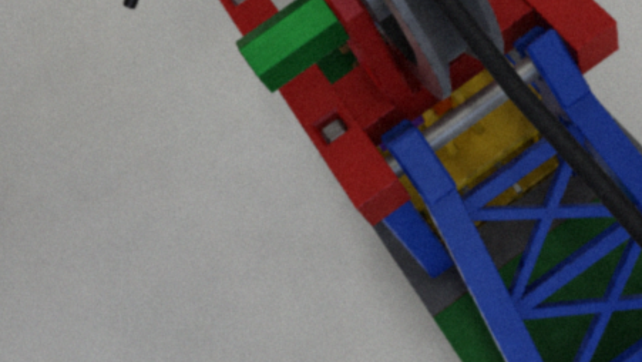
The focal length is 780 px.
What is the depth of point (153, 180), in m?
0.458
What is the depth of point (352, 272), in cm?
39.8
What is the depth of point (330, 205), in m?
0.418
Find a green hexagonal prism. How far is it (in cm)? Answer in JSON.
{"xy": [303, 19], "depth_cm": 18.8}
